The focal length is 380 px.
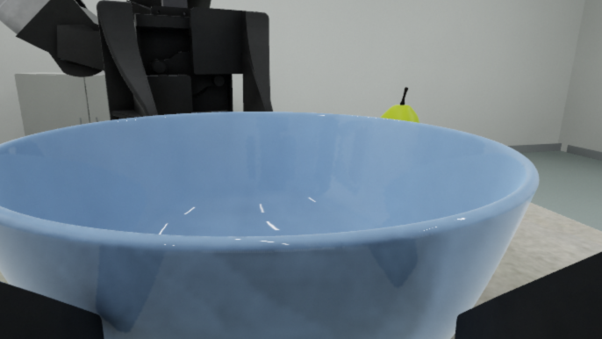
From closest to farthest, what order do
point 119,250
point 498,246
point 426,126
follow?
point 119,250
point 498,246
point 426,126

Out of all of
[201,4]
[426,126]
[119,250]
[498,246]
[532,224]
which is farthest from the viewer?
[201,4]

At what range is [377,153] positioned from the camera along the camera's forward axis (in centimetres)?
23.2

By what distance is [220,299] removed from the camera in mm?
71

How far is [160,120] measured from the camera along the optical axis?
0.226m

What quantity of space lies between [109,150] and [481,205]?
0.182 m

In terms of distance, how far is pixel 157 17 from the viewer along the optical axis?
28.6 cm

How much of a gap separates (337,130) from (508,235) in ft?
0.522

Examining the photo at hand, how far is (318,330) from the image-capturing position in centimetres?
7.8

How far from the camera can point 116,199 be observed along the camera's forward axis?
0.198m

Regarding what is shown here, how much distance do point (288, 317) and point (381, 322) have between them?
22 mm

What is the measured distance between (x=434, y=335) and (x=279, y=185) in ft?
0.547

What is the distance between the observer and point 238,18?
30.8 centimetres

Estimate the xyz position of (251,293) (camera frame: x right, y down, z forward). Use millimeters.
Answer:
(-9, 23, 70)

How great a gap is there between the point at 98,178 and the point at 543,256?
26.6 centimetres

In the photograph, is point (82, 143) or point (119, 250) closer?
point (119, 250)

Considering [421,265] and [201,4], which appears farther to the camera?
[201,4]

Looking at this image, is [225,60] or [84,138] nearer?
[84,138]

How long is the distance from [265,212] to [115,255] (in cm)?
18.1

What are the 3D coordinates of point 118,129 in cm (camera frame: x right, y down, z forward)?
(-9.9, -2.2, 20.5)

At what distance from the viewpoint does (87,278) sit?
0.074m

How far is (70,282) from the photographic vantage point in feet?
0.249

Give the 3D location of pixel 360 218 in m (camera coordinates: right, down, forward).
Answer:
(0.036, 0.030, 0.232)
